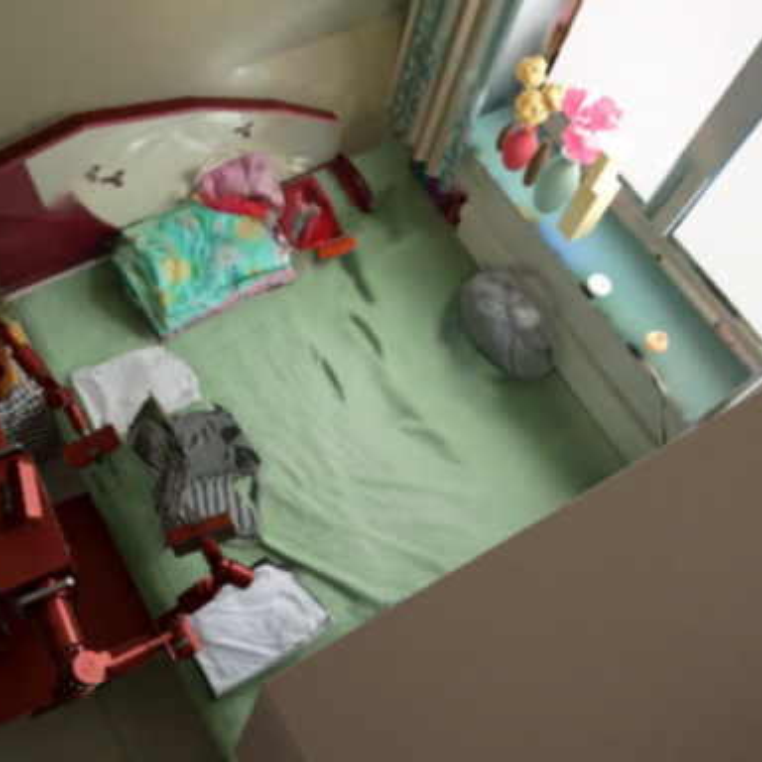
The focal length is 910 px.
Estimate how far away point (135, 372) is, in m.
2.903
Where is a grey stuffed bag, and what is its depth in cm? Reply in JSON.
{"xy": [497, 322], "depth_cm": 300.7}
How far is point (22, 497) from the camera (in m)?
1.960
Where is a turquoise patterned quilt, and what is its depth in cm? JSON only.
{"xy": [187, 254], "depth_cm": 294.6}
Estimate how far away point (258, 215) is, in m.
3.013
